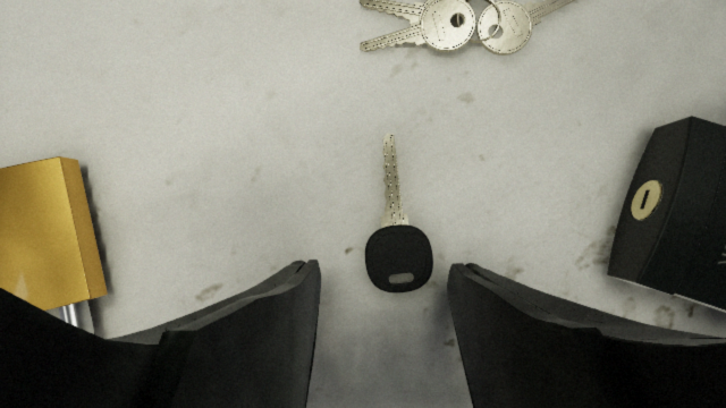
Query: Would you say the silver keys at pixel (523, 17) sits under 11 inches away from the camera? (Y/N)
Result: Y.
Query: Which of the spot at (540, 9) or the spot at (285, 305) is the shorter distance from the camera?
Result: It's the spot at (285, 305).
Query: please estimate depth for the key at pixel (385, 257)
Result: I'd estimate 6 inches.
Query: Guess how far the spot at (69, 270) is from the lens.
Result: Depth: 6 inches.
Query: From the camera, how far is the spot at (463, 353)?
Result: Depth: 5 inches.
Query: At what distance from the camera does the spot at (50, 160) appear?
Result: The camera is 6 inches from the spot at (50, 160).
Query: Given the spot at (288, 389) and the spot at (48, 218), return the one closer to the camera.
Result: The spot at (288, 389) is the nearer one.
